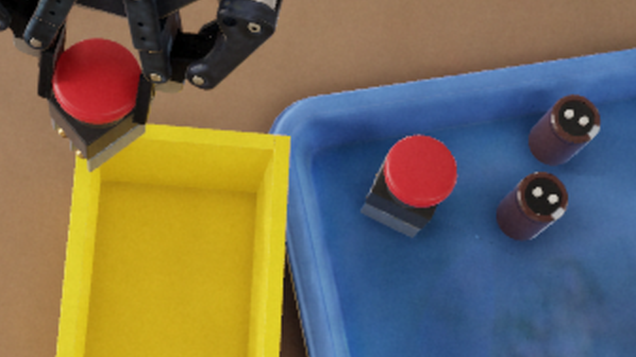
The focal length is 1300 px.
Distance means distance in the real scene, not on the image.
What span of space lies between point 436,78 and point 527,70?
5.6 centimetres

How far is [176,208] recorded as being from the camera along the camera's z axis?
74.8 centimetres

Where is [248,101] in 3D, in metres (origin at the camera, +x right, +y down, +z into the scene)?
(-0.042, -0.046, 0.777)

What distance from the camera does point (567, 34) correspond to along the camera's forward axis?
0.820 metres

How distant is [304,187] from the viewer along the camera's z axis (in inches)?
29.65

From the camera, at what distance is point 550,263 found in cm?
77.1

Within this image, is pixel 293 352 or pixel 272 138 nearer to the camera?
pixel 272 138

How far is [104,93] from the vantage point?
22.71 inches

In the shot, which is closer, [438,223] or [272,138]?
[272,138]

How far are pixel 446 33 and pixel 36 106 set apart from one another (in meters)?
0.254

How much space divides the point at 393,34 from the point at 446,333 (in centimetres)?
18.8

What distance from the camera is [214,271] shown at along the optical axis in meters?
0.741

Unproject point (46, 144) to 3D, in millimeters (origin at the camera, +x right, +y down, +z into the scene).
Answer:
(-157, -20, 752)

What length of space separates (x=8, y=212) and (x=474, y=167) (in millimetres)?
275

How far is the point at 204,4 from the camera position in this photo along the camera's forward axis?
2.593 ft

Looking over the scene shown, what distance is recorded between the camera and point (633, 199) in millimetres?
790
